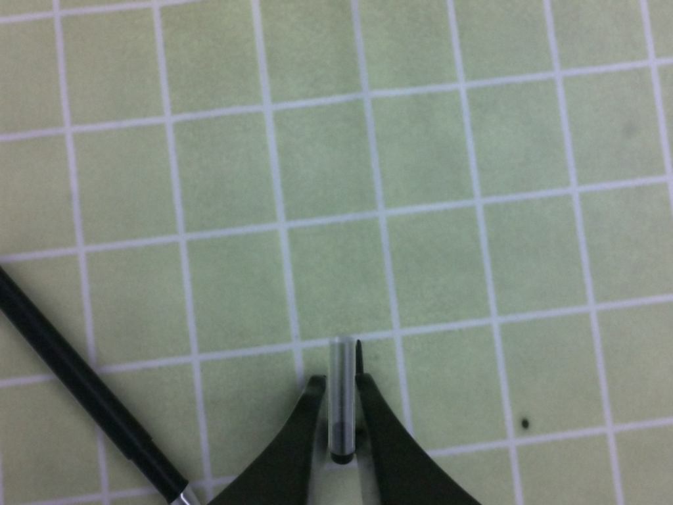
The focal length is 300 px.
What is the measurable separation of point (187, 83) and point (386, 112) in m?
0.080

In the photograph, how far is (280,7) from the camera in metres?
0.120

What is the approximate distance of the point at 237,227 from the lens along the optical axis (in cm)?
11.6

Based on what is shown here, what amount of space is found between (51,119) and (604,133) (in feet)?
0.722

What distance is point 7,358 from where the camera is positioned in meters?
0.114

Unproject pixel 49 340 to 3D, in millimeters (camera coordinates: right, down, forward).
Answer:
(-104, 32, 108)

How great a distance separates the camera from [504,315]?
4.61 inches

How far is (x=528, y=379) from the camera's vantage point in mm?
116

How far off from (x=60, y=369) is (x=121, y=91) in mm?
107

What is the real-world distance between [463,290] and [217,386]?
103 mm

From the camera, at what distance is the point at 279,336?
0.379 feet

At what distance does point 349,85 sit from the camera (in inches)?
4.65

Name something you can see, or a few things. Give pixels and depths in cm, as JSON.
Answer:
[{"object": "black pen", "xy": [162, 478], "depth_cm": 10.6}]

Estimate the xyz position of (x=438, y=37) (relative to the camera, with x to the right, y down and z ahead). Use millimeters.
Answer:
(41, -87, 120)

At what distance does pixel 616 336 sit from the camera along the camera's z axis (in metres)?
0.117
